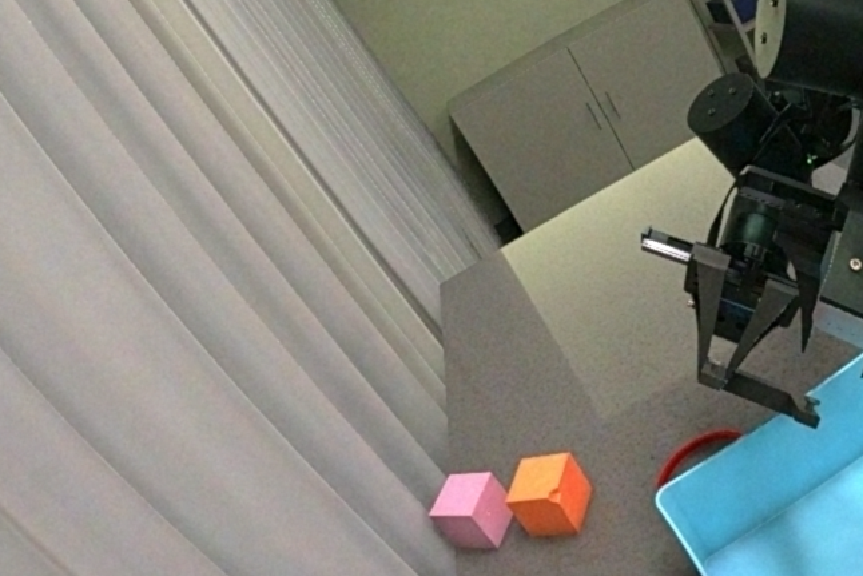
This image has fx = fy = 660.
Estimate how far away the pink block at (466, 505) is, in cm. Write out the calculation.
True span ≈ 8.5 cm
Endpoints: (440, 492), (507, 527)
Span in pixels = √((507 − 440)² + (527 − 492)²) = 76 px
Distance = focal length × true span ÷ span in pixels = 660 × 8.5 ÷ 76 = 73.8 cm
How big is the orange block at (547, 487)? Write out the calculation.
True span ≈ 8.4 cm
Endpoints: (546, 455), (550, 534)
Span in pixels = √((550 − 546)² + (534 − 455)²) = 79 px
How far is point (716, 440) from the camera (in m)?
0.621
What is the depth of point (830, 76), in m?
0.232
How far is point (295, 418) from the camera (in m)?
0.607
